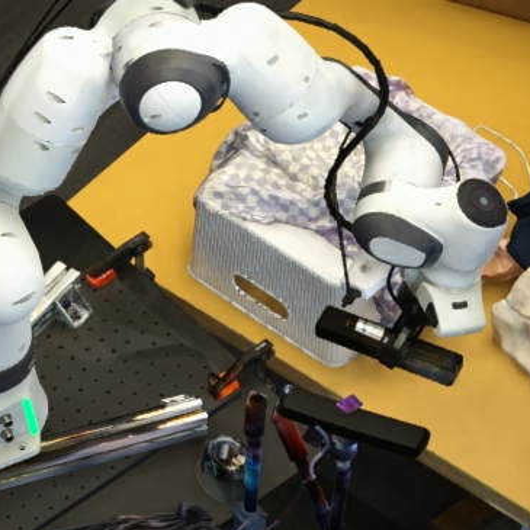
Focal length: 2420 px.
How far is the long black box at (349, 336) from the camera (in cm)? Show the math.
Real size ~ 4.8 cm
Opposite edges: (345, 348), (358, 315)
Size in the image = sqrt((358 - 345)**2 + (348 - 315)**2) = 35 px
Depth = focal length * real size / size in the image = 2420 * 4.8 / 35 = 331.9 cm
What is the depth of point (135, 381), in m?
3.241
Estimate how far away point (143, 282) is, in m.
3.371
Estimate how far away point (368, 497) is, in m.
4.153
